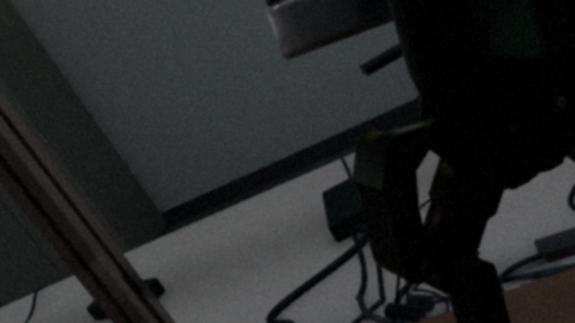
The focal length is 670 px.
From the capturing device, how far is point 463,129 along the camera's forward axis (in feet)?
0.851

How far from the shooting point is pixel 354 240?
1.082 meters

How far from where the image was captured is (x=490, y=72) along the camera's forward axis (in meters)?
0.242

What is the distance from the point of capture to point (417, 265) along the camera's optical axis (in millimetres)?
256

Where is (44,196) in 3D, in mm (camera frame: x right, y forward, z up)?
(-252, 732, -38)

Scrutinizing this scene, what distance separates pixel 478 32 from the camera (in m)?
0.236

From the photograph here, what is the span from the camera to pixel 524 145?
0.892 feet

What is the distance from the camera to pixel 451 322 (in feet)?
2.415

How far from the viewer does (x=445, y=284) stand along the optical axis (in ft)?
0.877

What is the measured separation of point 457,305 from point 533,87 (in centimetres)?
9.9

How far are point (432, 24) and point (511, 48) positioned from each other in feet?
0.118

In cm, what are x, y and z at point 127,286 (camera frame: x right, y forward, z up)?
(-17.9, 77.9, -14.2)

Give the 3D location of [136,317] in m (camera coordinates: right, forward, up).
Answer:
(-0.171, 0.784, -0.179)

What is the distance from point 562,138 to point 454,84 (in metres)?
0.061

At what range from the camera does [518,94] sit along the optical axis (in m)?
0.267
